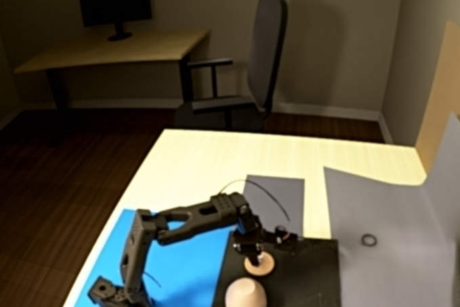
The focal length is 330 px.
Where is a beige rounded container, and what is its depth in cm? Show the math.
Location: (240, 304)
Edge pixels: (225, 300), (266, 300)
Apparent span = 266 - 225 = 41 px
Real span: about 7.6 cm
Distance from the camera = focal length * real span / apparent span = 330 * 7.6 / 41 = 61.2 cm
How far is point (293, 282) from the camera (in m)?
0.671
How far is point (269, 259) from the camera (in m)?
0.711
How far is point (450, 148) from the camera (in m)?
0.729
